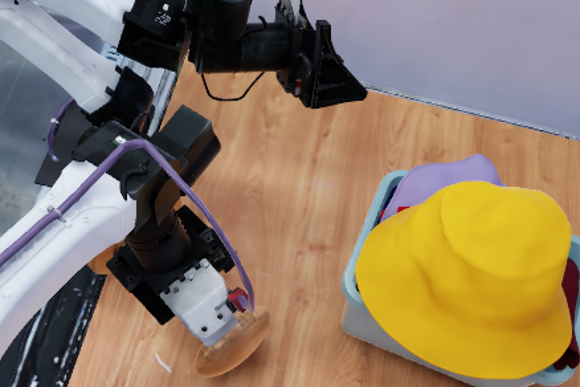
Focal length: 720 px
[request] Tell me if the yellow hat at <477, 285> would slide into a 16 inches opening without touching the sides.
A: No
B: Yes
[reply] B
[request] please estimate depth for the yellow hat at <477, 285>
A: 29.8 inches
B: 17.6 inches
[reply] A
